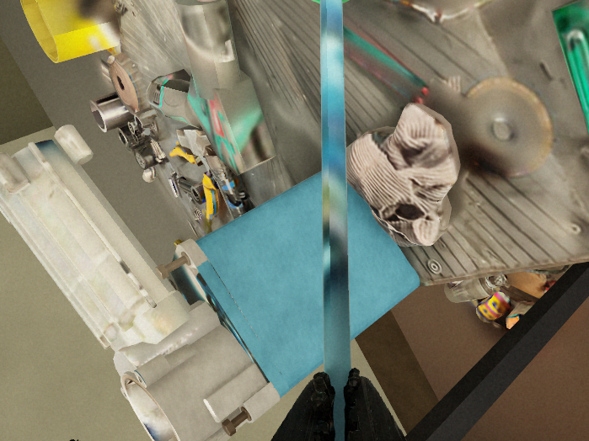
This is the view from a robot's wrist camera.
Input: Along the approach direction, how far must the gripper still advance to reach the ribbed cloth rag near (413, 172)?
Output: Approximately 0.253 m
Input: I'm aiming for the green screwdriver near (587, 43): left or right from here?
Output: Right
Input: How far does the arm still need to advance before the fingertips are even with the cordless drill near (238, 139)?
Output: Approximately 0.419 m
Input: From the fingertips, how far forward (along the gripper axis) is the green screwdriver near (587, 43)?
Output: Approximately 0.181 m
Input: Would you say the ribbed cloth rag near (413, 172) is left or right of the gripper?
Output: Right
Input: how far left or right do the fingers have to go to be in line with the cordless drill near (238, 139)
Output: 0.103 m to the left
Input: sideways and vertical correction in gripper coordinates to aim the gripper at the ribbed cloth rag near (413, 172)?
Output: 0.050 m to the right, 0.039 m down
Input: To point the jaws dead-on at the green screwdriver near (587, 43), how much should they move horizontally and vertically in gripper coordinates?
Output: 0.116 m to the right, 0.051 m up
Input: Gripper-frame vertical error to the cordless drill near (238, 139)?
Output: 0.061 m down
